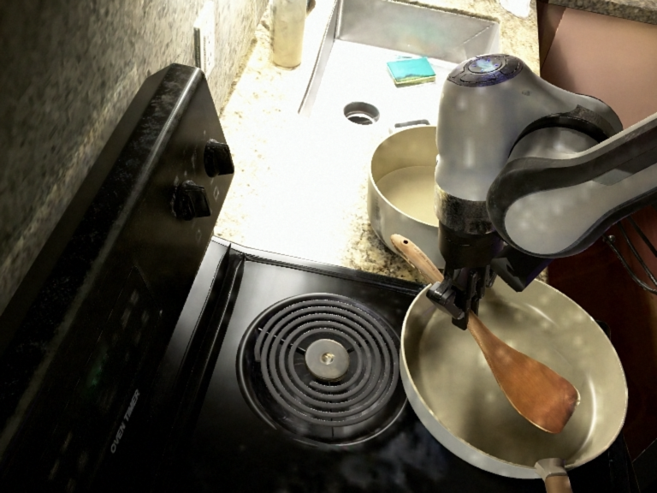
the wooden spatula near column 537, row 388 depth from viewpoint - 87.6 cm
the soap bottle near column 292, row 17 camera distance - 132.7 cm
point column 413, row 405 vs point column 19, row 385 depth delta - 31.3 cm
